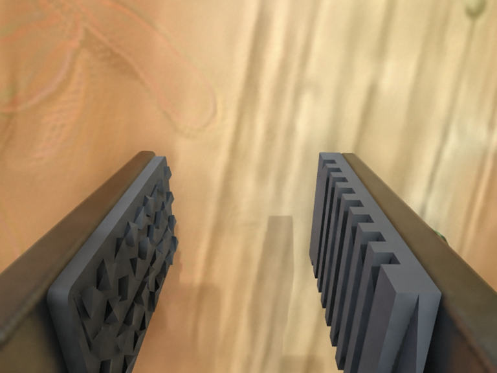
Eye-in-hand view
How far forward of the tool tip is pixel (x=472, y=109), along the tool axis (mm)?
47 mm or so.
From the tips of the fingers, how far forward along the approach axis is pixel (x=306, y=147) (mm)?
Around 40 mm to go.
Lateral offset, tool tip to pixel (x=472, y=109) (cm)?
7 cm right, more or less.
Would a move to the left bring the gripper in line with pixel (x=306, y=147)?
no
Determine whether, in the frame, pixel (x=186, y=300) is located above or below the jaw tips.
Pixel (x=186, y=300) appears below the jaw tips in the frame.
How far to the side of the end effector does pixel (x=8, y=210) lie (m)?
Approximately 0.08 m left.
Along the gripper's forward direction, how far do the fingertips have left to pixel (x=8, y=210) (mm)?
28 mm forward.
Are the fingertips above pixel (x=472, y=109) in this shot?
No.
